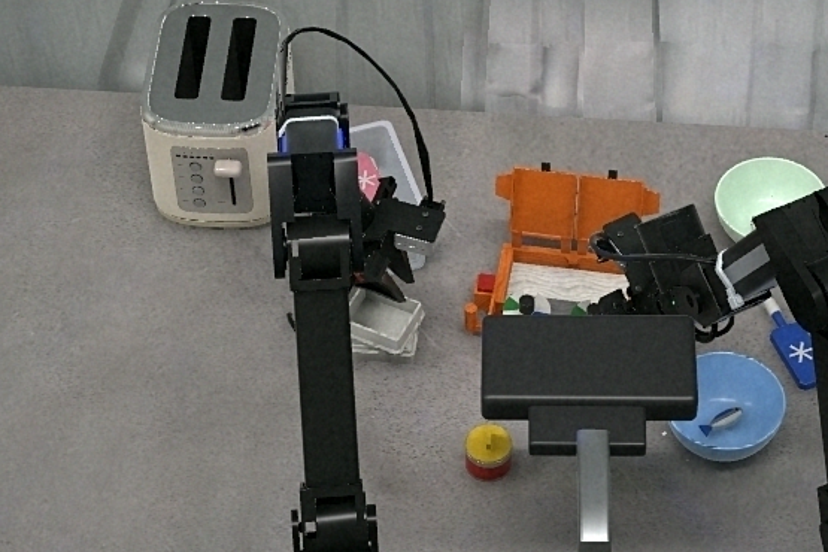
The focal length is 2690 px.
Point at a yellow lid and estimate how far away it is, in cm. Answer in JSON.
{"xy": [493, 439], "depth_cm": 284.6}
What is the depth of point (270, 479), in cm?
286.0
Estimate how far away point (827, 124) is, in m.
3.21
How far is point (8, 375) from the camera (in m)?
2.95
